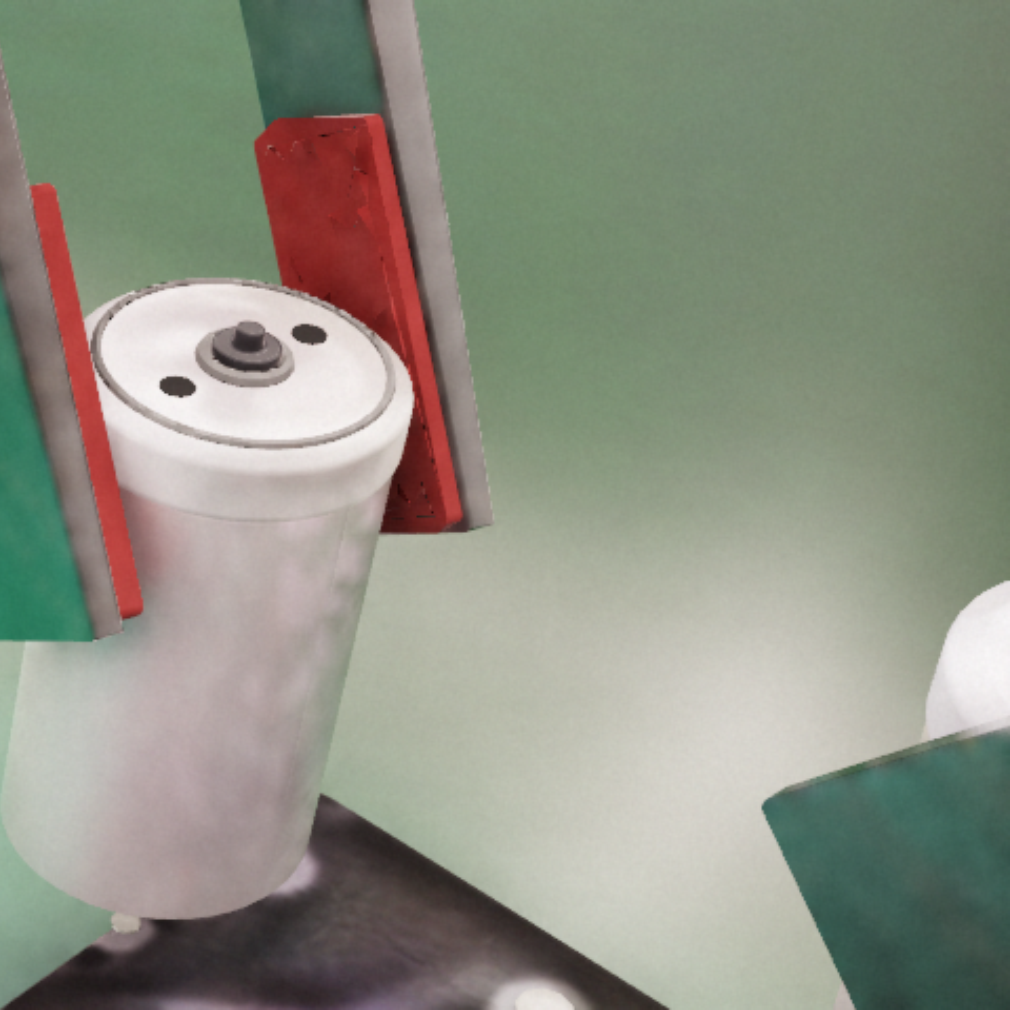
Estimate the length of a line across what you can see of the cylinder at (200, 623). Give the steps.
Actual size ~ 6.7 cm
Edge pixels: (146, 917), (263, 282)
Size in the image = sqrt((263 - 146)**2 + (917 - 282)**2) = 646 px
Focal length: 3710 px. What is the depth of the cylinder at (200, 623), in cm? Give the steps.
Depth = focal length * actual size / size in the image = 3710 * 6.7 / 646 = 38.5 cm
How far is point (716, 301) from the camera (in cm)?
58.3
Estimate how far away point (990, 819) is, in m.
0.274
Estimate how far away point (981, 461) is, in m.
0.557
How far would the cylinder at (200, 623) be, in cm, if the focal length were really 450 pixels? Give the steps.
Depth = focal length * actual size / size in the image = 450 * 6.7 / 646 = 4.7 cm
